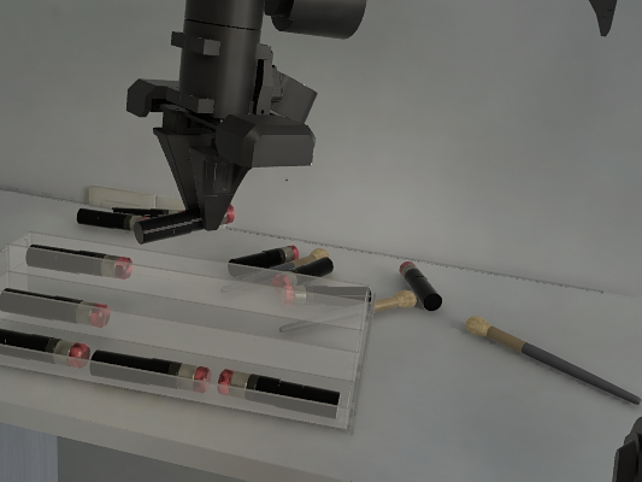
Which one is more distant from the lens: the spot at pixel (202, 43) or the spot at pixel (148, 200)? Reply in plain English.
=> Between the spot at pixel (202, 43) and the spot at pixel (148, 200), the greater distance from the camera belongs to the spot at pixel (148, 200).
Which one is more distant from the lens: the spot at pixel (436, 299) or the spot at pixel (190, 176)? Reply in plain English.
=> Between the spot at pixel (436, 299) and the spot at pixel (190, 176), the greater distance from the camera belongs to the spot at pixel (436, 299).
Taking 30 centimeters as the threshold, is the spot at pixel (258, 83) beyond it from the camera? Return a boolean.
=> True
